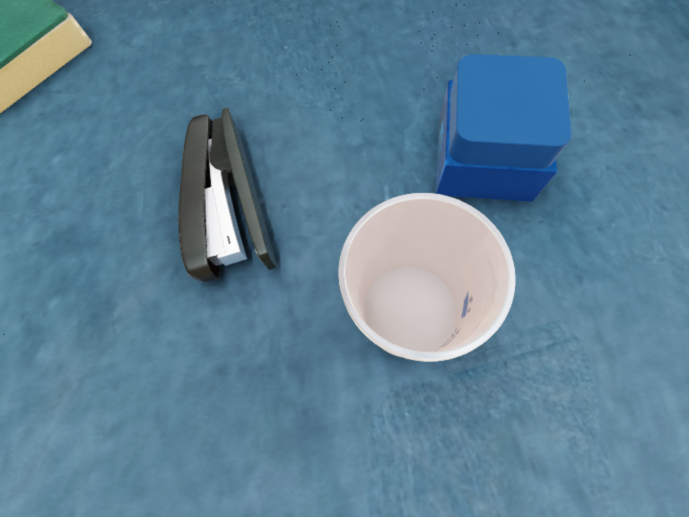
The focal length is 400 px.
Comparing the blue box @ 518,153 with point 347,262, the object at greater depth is the blue box @ 518,153.
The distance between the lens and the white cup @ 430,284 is 9.8 in.
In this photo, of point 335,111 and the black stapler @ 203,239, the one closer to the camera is the black stapler @ 203,239.
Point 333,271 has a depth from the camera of 10.5 in.
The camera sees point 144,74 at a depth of 13.1 in.
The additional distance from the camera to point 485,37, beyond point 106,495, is 3.7 in.
